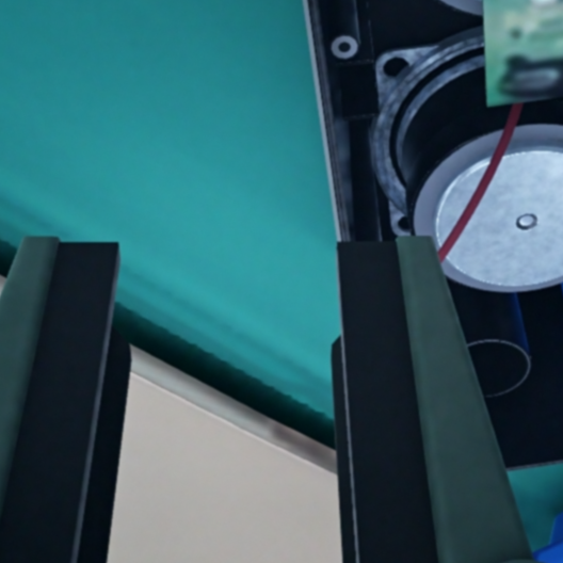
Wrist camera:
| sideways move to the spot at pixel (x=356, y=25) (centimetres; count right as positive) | +2.2 |
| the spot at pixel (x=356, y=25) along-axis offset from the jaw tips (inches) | 3.5 |
